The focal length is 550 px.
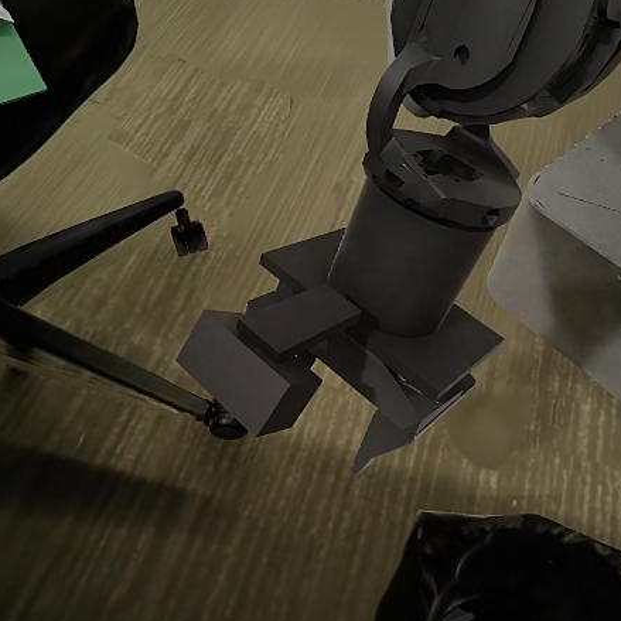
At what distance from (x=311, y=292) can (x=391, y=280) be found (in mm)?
32

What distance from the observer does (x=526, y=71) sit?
164mm

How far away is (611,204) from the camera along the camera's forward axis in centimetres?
67.7

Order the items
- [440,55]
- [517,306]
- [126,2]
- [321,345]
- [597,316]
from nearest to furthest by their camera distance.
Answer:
[440,55] < [321,345] < [126,2] < [597,316] < [517,306]

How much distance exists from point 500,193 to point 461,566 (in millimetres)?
374

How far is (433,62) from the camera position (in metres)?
0.173

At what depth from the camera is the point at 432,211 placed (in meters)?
0.192

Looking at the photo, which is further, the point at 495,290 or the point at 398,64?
the point at 495,290

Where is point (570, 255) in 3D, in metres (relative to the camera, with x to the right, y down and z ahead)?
(0.316, -0.066, 0.670)

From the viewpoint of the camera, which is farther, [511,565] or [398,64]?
[511,565]

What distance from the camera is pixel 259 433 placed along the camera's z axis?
6.99 inches

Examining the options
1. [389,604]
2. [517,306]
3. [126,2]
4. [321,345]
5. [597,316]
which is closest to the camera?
[321,345]

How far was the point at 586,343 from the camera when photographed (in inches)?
28.53

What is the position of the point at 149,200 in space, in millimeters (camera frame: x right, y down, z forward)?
(-260, -176, 905)

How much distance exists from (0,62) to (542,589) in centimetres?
63.8

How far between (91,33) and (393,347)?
390mm

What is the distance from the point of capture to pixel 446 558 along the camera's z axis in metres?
0.434

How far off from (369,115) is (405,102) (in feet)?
0.101

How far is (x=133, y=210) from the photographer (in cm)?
88.2

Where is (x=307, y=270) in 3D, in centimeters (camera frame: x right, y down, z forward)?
(-0.1, -1.8, 25.4)

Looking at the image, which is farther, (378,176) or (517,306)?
(517,306)

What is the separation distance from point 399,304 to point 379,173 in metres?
0.055

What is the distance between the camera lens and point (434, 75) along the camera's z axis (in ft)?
0.570
